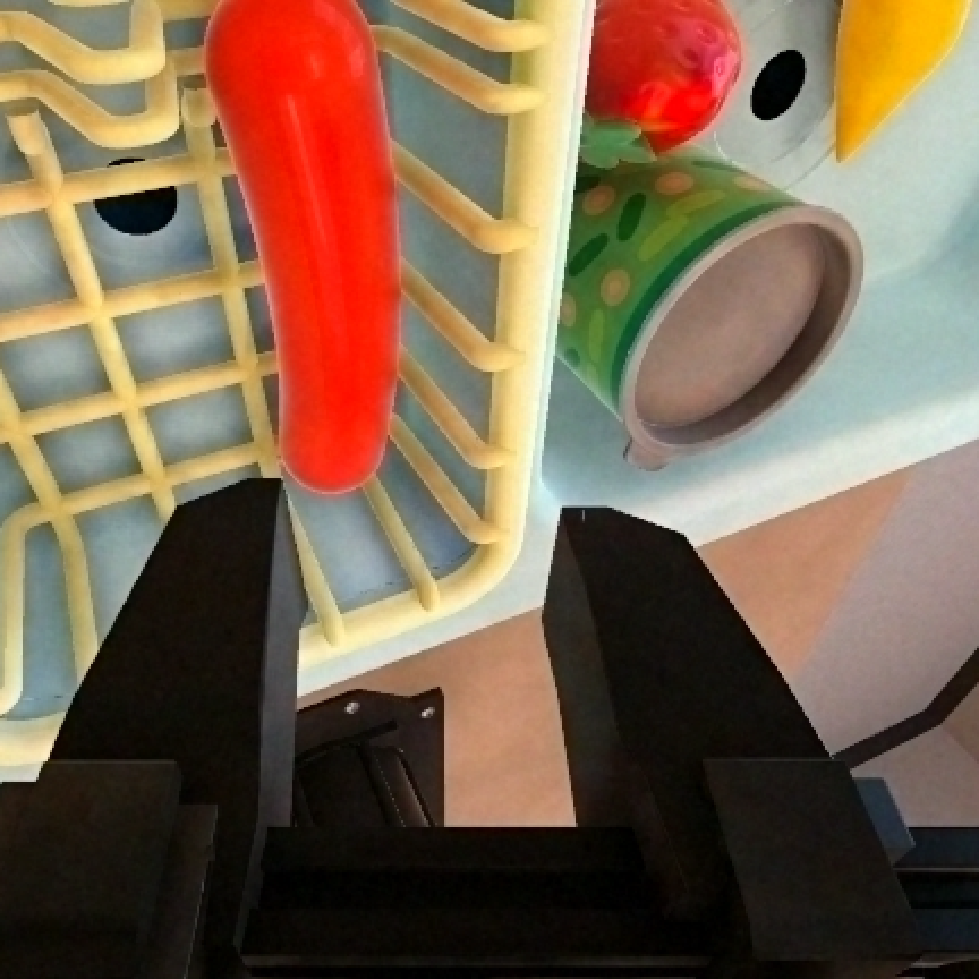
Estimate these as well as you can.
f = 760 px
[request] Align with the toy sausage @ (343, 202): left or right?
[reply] left
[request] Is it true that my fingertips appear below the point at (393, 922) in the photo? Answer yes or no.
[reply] no
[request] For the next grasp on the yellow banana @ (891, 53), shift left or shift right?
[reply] right
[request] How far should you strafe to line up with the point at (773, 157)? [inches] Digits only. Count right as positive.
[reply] +4.1
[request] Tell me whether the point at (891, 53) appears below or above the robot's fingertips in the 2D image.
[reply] above
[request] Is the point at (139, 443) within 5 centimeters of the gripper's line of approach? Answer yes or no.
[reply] no
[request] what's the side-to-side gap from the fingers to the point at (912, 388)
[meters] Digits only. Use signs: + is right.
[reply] +0.154
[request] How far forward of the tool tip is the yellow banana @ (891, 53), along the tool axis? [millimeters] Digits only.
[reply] 139
